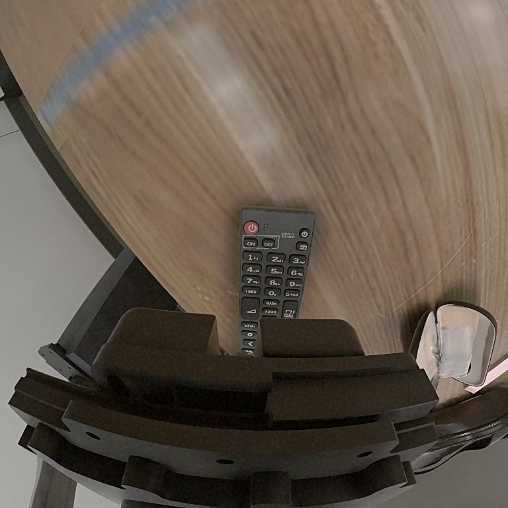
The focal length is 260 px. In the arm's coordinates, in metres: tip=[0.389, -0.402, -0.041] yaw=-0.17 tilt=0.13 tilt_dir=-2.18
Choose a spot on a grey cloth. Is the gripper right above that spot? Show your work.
Grey cloth: pixel (450, 321)
Going straight down, the gripper lands at: (245, 317)
Error right in the image ≈ 0.183 m
Error up in the image ≈ -0.002 m
Image right, in the arm's axes = (cos(yaw), sin(yaw)) = (cos(-0.17), sin(-0.17)) = (0.986, -0.169)
Image up, in the arm's axes = (-sin(yaw), cos(yaw)) = (0.169, 0.986)
Move = error right * image right + error up * image up = 0.183 * (0.986, -0.169) + (-0.002) * (0.169, 0.986) = (0.180, -0.033) m
New position = tip + move = (0.389, -0.402) + (0.180, -0.033) = (0.569, -0.435) m
Length of the move = sqrt(0.180^2 + (-0.033)^2) = 0.183 m
Lined up (within 0.02 m)? 0.183 >= 0.02, so no
